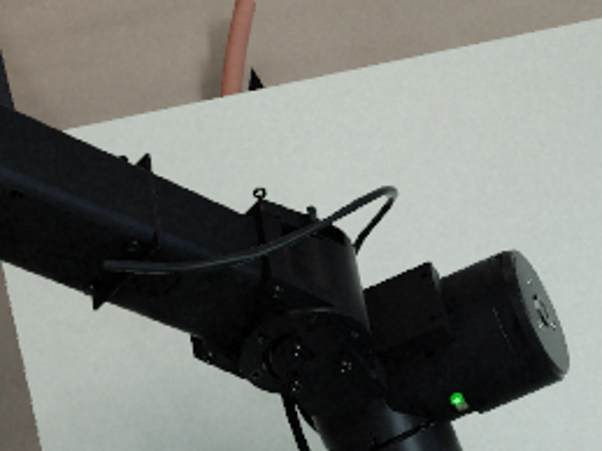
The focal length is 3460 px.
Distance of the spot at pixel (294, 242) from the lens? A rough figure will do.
1.4 m.
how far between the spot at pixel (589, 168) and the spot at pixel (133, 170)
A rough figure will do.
Roughly 0.4 m in a straight line.
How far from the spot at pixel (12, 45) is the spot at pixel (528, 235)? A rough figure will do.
I'd say 1.2 m.
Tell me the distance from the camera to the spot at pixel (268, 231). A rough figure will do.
Roughly 1.5 m from the viewpoint.
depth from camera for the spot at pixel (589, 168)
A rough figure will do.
Roughly 1.8 m from the viewpoint.
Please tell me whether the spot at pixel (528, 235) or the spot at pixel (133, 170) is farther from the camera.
The spot at pixel (528, 235), I'd say.
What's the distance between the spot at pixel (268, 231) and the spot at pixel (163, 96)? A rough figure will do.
1.4 m or so.
